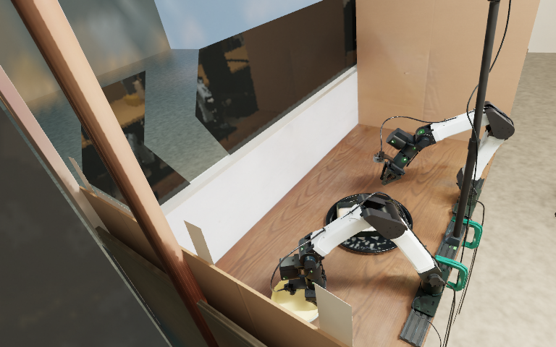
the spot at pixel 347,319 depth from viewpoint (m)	0.36
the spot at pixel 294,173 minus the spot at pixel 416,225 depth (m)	0.34
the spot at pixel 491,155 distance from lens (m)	1.18
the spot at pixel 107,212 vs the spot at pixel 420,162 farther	spot at pixel 420,162
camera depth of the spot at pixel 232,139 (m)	1.29
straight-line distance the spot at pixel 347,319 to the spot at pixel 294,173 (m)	1.31
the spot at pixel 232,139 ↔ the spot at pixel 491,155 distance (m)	0.99
